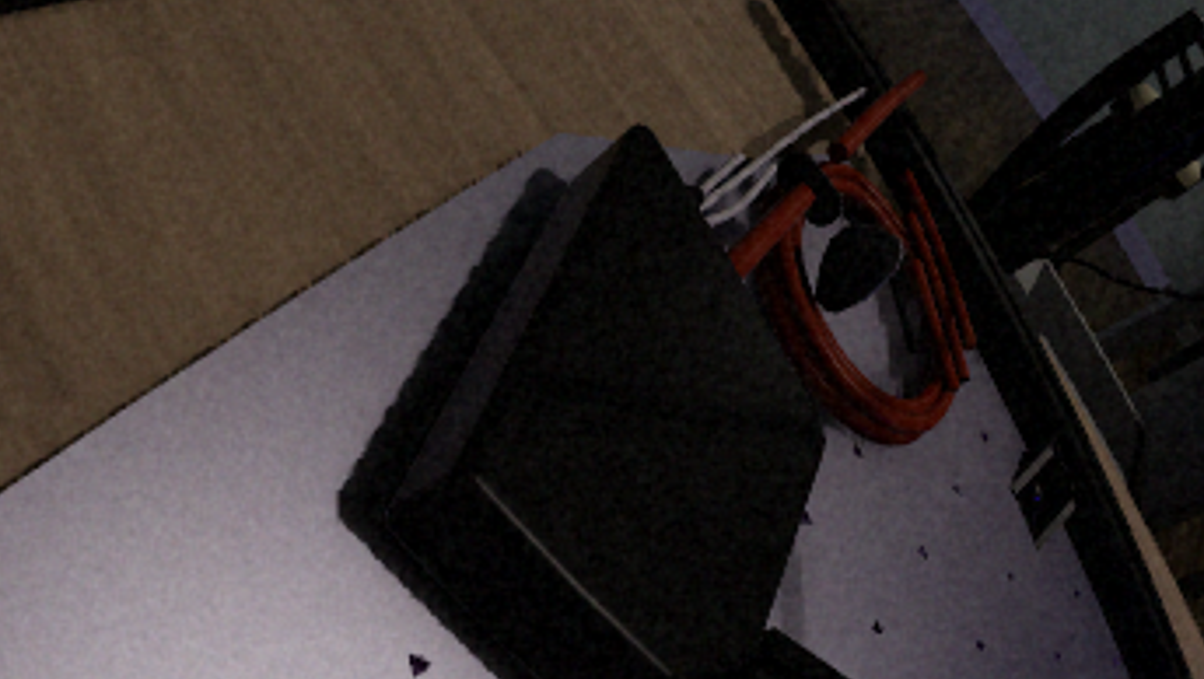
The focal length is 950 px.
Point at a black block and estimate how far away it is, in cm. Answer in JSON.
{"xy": [645, 351], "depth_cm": 19.4}
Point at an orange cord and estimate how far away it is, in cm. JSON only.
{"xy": [799, 320], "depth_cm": 27.2}
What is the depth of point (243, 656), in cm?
14.6
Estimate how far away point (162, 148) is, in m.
0.20
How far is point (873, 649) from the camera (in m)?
0.24
